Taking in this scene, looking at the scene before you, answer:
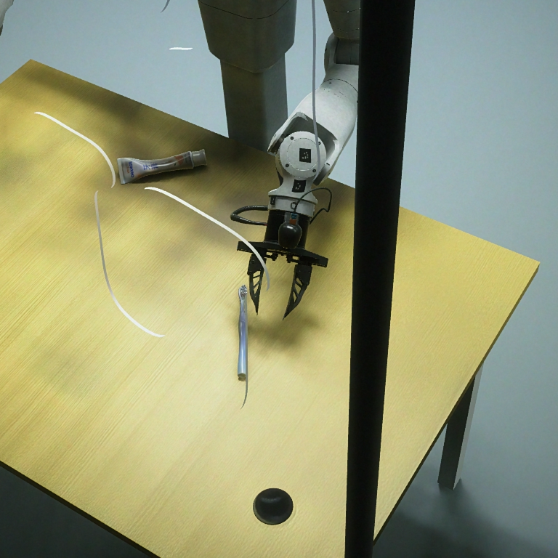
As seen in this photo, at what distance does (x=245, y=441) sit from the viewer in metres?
1.55

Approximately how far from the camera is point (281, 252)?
1.61 metres

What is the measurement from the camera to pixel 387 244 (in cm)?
49.8

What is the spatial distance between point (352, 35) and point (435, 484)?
1.09 m

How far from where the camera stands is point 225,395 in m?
1.61

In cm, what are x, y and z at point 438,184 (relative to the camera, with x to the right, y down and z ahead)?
(47.4, -28.0, 294.9)

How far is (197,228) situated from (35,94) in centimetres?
54.9

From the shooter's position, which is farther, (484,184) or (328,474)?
(484,184)

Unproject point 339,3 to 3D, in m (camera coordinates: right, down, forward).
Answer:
(0.104, -0.471, 1.697)

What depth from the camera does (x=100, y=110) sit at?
2081mm

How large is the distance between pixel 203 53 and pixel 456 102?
883mm

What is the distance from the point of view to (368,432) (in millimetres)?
630

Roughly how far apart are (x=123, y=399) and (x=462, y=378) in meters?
0.55

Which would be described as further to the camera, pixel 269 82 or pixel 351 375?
pixel 269 82

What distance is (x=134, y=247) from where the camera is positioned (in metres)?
1.82

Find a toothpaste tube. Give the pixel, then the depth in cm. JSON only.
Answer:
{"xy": [132, 173], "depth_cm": 193.1}

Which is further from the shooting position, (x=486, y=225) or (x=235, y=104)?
(x=486, y=225)

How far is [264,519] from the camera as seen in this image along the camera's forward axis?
1.46 m
